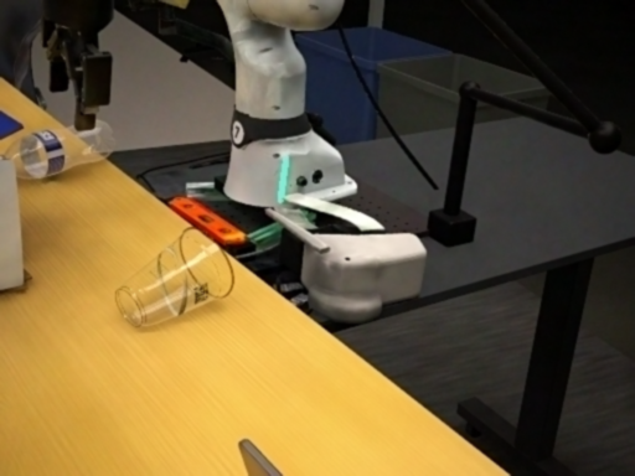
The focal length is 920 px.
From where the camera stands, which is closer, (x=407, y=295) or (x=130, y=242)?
(x=130, y=242)

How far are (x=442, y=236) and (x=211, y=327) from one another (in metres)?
0.631

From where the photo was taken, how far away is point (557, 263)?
1.531 metres

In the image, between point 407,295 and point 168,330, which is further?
point 407,295

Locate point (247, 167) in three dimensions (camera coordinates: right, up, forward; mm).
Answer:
(-111, 111, 1468)

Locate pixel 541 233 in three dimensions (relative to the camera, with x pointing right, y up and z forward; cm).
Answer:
(39.2, 0.8, 161.7)

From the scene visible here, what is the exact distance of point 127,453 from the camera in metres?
0.804

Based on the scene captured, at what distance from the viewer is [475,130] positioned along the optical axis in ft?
7.044

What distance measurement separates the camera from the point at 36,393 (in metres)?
0.875

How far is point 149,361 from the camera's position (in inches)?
36.94

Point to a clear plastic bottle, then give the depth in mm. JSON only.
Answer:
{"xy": [56, 156], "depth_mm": 1343}

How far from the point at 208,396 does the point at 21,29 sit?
1241 mm

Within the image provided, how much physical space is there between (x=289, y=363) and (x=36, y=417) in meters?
0.254

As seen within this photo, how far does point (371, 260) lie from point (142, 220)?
0.319 meters

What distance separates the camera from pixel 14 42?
1921 mm

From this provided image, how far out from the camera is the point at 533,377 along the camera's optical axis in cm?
228.6

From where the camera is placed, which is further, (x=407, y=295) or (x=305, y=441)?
(x=407, y=295)

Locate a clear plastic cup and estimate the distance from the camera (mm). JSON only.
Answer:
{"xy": [189, 283], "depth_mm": 988}

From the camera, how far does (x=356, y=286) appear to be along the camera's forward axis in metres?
1.290
